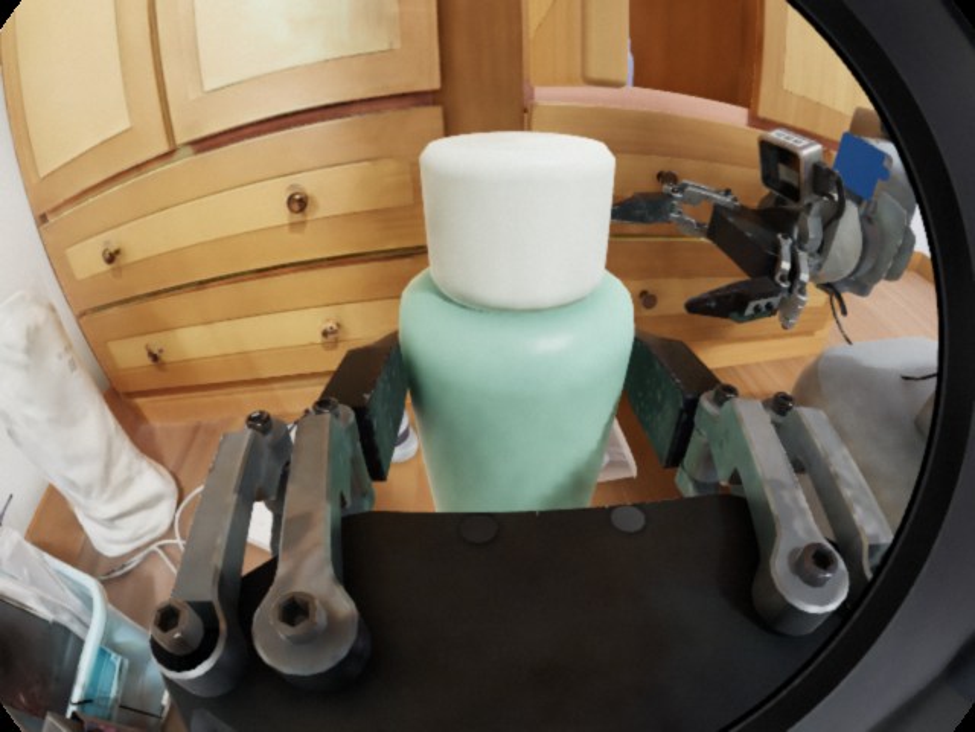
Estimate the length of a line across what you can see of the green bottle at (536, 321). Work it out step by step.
Actual size ≈ 5.5 cm
Edge pixels: (399, 321), (633, 321)
Size in pixels = 633 − 399 = 234 px
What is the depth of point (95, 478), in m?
0.380
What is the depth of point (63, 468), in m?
0.329
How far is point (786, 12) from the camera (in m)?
0.331
